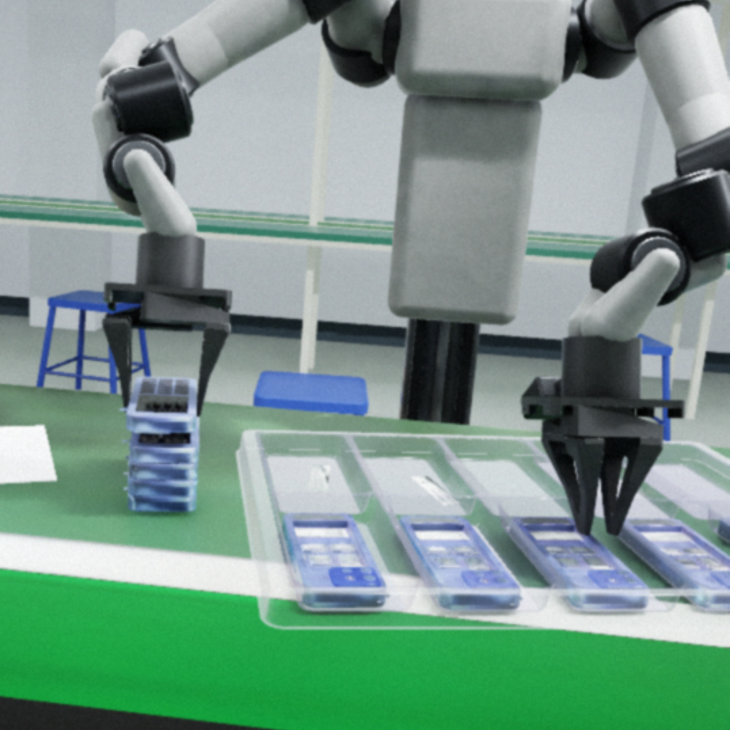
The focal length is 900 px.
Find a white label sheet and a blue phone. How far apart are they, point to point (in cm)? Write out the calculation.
White label sheet: pixel (29, 453), depth ≈ 83.2 cm
Blue phone: pixel (154, 414), depth ≈ 70.1 cm
Offset in the image plane ≈ 14.2 cm
Depth offset = 83.2 - 70.1 = 13.1 cm
Straight-line distance = √(offset in the image plane² + depth offset²) = √(14.2² + 13.1²) = 19.3 cm
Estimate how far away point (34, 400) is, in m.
1.011
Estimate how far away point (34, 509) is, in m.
0.709
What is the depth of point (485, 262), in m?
1.142
